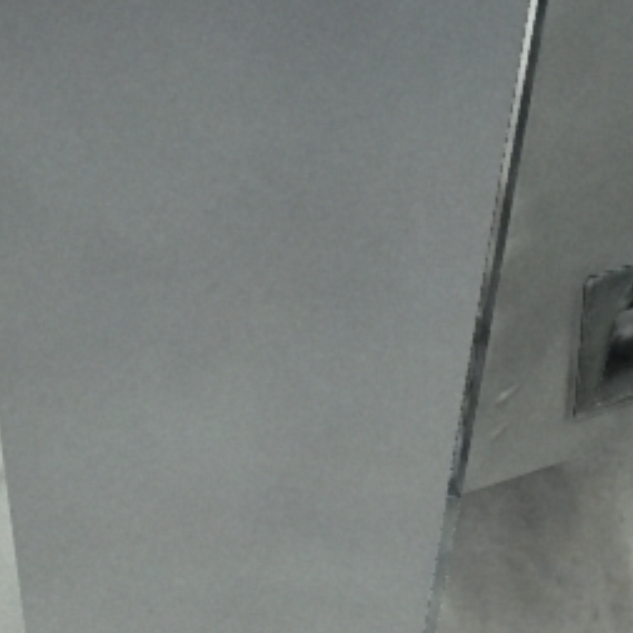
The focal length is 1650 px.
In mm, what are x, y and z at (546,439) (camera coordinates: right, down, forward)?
(148, 79, 1056)

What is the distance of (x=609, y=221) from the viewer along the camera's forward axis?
0.938 meters

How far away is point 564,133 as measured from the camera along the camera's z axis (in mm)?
874

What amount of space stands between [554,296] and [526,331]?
2.7 cm

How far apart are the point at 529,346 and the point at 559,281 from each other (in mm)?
50

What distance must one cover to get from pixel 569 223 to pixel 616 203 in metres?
0.031

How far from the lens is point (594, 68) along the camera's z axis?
0.851m

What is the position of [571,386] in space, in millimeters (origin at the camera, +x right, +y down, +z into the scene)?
(160, 44, 1029)

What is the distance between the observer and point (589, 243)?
943 mm

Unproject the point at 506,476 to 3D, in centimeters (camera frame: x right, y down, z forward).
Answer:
(12.3, 10.4, 106.6)

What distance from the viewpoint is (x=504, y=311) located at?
0.951 meters

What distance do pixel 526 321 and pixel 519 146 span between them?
0.134m

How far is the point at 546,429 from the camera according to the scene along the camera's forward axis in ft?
3.441

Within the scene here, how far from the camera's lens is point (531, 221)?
0.909 meters

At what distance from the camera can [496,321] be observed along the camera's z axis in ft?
3.131

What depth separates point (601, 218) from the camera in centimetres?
93.3
